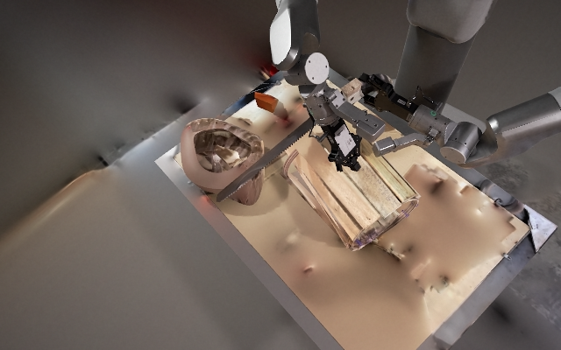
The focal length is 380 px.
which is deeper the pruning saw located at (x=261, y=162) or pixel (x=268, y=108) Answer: That's pixel (x=268, y=108).
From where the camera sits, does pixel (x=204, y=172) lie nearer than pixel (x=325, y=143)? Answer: no
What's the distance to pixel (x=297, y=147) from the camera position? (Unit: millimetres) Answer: The camera is 950 millimeters from pixel (x=297, y=147).
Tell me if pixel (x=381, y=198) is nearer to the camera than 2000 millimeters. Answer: yes
